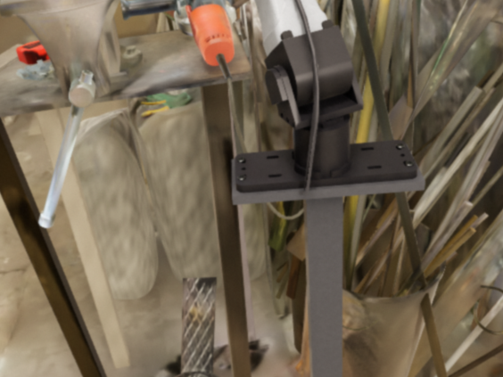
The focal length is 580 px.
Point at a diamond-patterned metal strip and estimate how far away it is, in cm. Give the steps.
Pixel: (199, 336)
Opposite edges: (196, 371), (199, 277)
Size in the image = sqrt((199 - 196)**2 + (371 - 277)**2) = 94 px
Actual size ~ 21.9 cm
Depth = focal length * actual size / size in the image = 580 * 21.9 / 94 = 135.1 cm
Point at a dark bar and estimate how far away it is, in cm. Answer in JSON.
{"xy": [435, 343], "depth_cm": 116.3}
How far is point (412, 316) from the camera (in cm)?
117.5
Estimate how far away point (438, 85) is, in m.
1.18
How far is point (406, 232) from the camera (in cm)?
113.5
